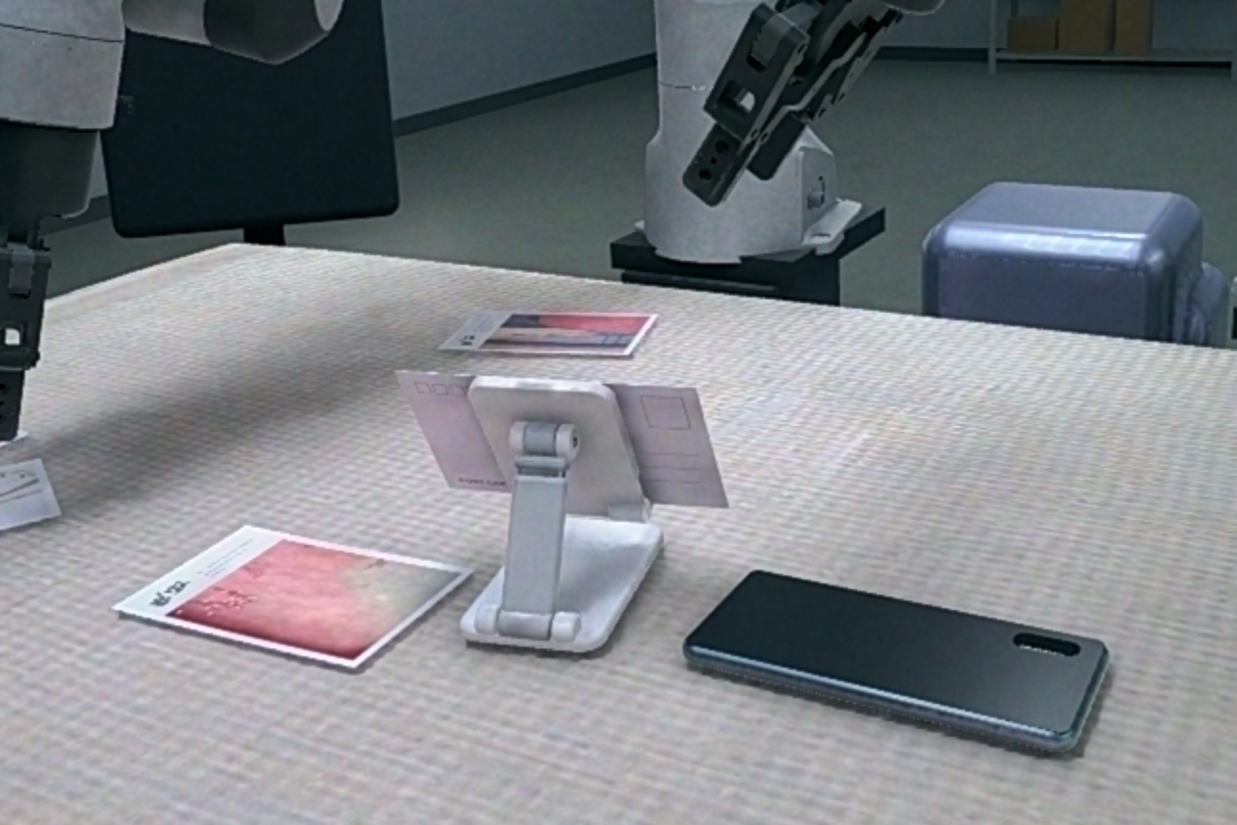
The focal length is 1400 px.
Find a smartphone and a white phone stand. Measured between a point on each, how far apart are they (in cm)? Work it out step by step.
Smartphone: pixel (750, 630), depth ~ 58.7 cm
White phone stand: pixel (572, 432), depth ~ 60.4 cm
Difference in the image plane ~ 11.1 cm
Depth difference = 60.4 - 58.7 = 1.7 cm
Straight-line distance = sqrt(difference in the image plane**2 + depth difference**2) = sqrt(11.1**2 + 1.7**2) = 11.2 cm
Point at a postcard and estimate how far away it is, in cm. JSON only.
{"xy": [670, 413], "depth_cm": 60.4}
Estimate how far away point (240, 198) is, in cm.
209.3
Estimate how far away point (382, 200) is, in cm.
214.3
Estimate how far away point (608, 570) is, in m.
0.645
